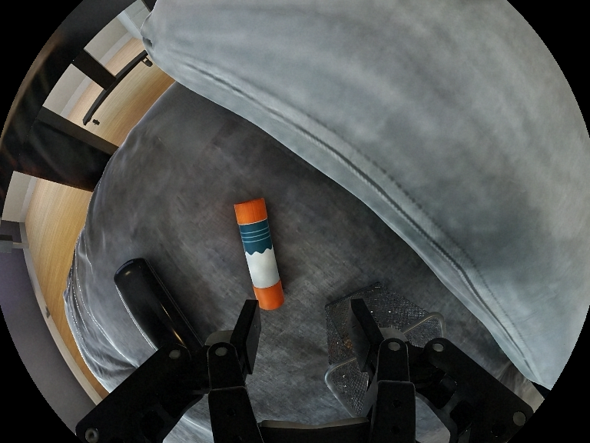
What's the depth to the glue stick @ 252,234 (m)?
0.175m
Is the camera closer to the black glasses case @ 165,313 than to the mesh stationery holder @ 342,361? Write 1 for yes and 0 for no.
0
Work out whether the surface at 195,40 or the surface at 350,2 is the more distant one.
The surface at 195,40
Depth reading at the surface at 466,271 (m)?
0.089m
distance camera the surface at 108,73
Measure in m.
0.653m
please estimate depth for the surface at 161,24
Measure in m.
0.078m
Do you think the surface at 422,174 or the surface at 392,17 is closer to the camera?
The surface at 392,17
